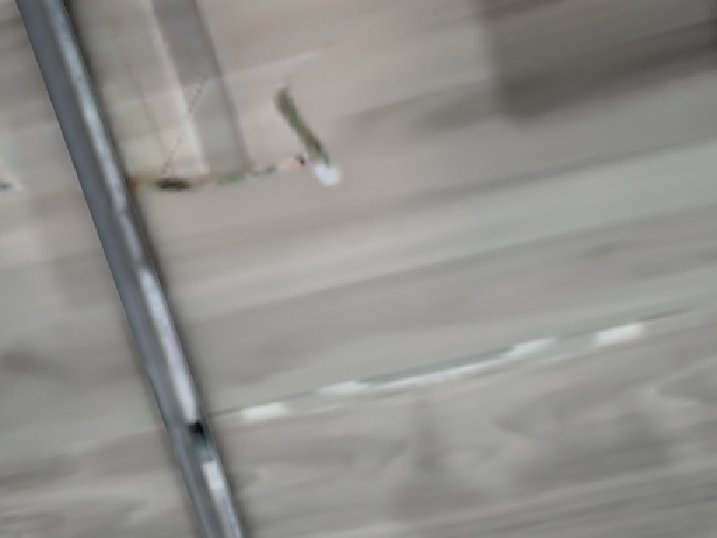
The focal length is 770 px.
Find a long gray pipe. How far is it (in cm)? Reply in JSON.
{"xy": [53, 27], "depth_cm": 38.1}
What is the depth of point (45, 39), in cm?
38.1
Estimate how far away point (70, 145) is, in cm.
39.1
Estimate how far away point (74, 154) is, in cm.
39.2
